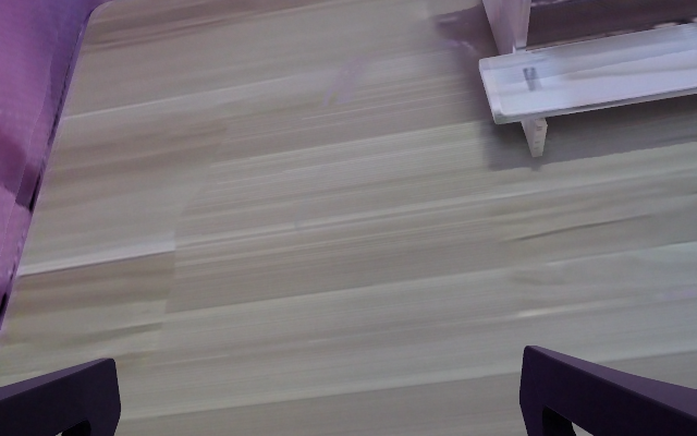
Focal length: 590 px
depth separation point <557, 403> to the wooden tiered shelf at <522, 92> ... 33.5 cm
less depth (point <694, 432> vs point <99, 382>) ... Point <694, 432>
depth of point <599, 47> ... 45.7 cm
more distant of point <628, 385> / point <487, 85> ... Point <487, 85>
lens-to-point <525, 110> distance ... 43.2 cm
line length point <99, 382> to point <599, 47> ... 44.7 cm
